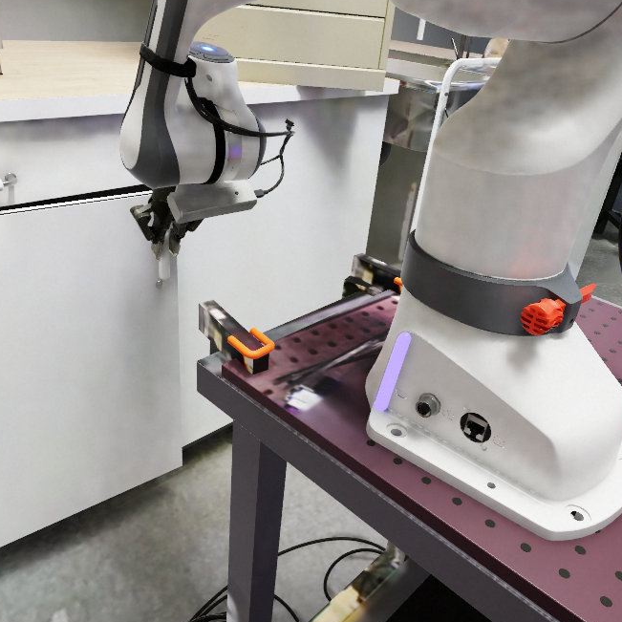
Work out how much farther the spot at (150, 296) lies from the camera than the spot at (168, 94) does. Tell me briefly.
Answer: By about 394 mm.
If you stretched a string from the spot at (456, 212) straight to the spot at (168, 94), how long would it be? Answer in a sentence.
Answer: That's roughly 409 mm.
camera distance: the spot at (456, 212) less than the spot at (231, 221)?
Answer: yes
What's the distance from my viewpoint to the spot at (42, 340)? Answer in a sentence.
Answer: Its depth is about 946 mm.
